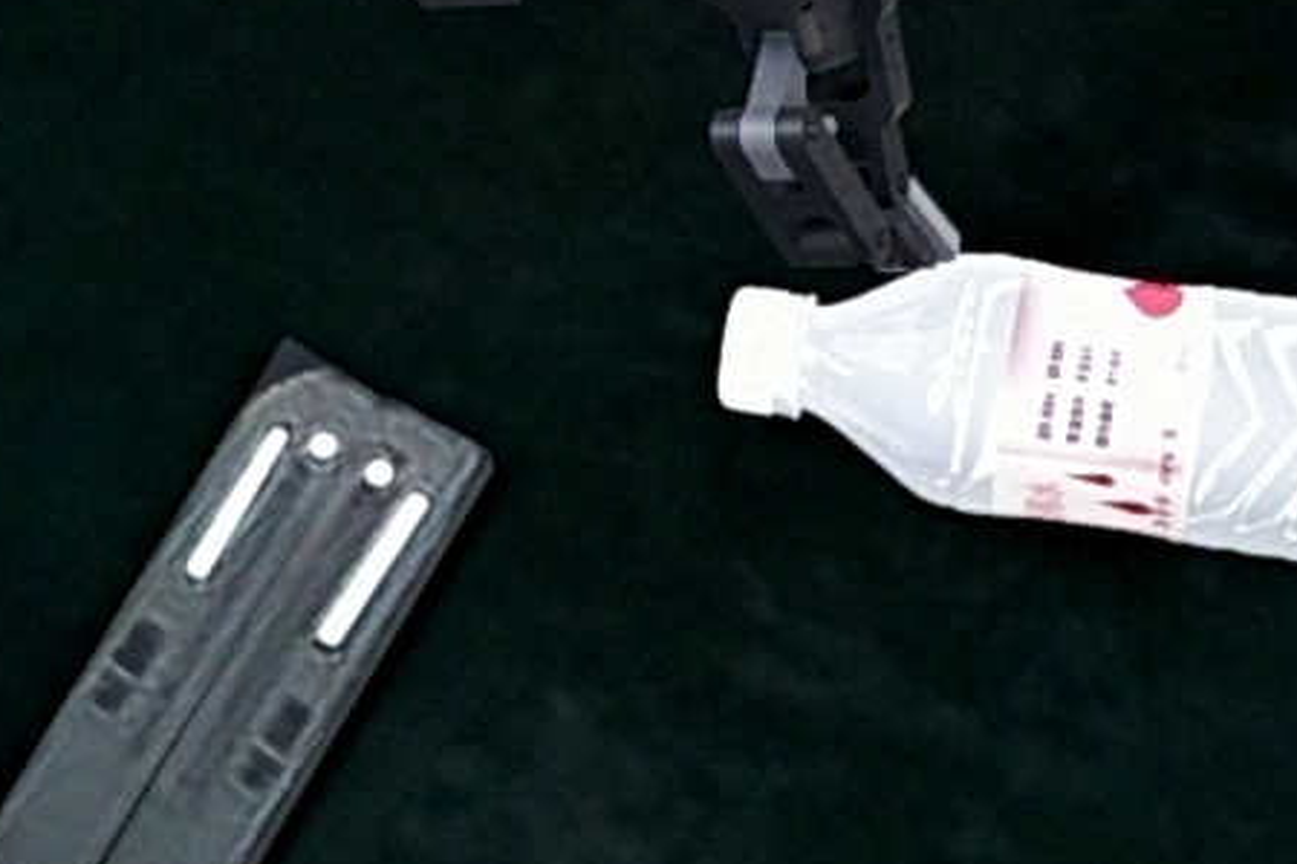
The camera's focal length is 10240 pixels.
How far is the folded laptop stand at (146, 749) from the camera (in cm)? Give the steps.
Real span ≈ 6.4 cm
Edge pixels: (66, 700), (277, 830)
Span in the image = sqrt((277 - 66)^2 + (830 - 700)^2) = 248 px
Depth = focal length * real span / span in the image = 10240 * 6.4 / 248 = 264.3 cm
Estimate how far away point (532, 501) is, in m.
2.653
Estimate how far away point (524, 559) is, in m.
2.646
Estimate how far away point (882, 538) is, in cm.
264.6
